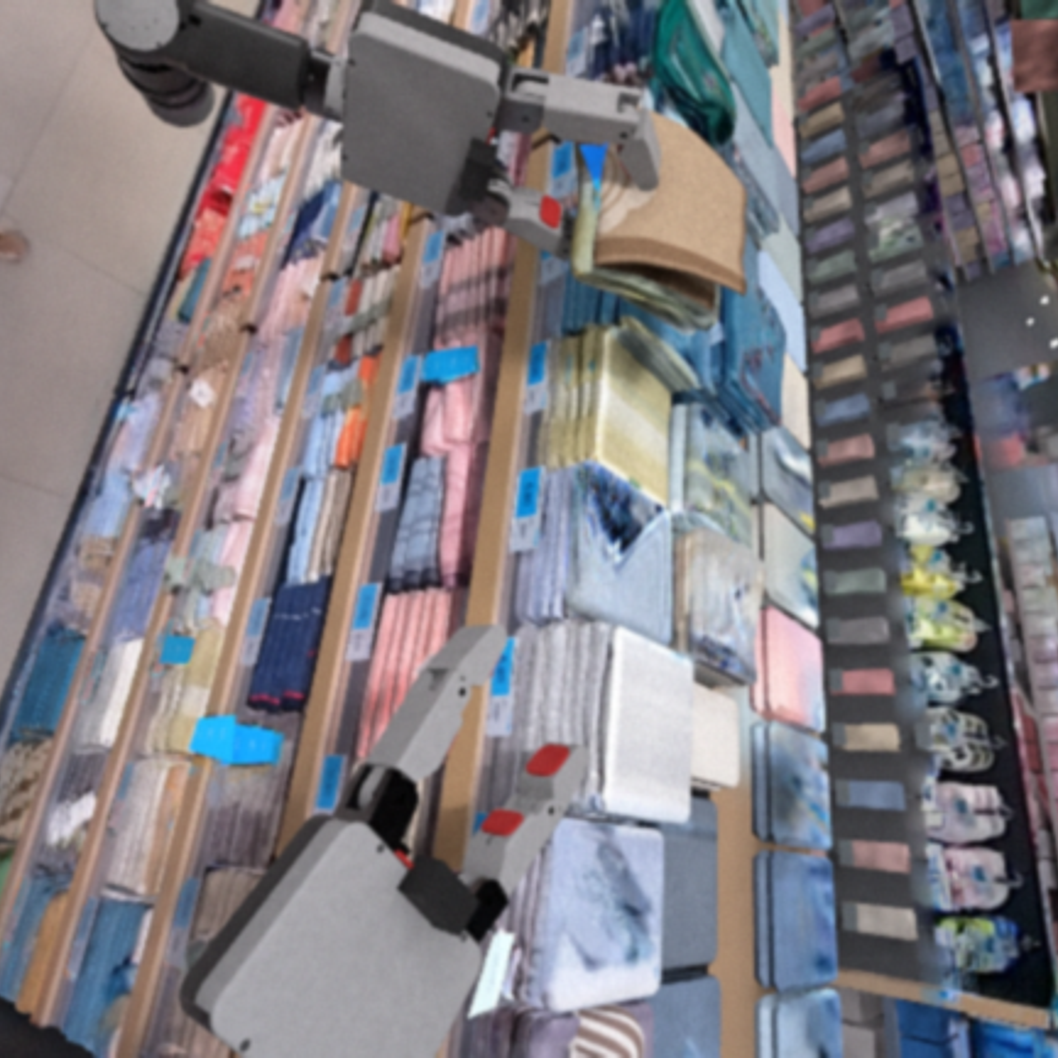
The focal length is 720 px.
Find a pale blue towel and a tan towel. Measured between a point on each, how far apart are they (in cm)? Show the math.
Pale blue towel: pixel (598, 939), depth: about 63.9 cm
Tan towel: pixel (669, 219), depth: about 60.7 cm
Difference in the image plane: about 62.6 cm
Depth difference = 63.9 - 60.7 = 3.2 cm
Distance = sqrt(difference in the image plane^2 + depth difference^2) = sqrt(62.6^2 + 3.2^2) = 62.7 cm
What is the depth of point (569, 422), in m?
0.813
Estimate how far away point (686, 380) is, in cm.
92.1
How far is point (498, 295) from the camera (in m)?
1.026
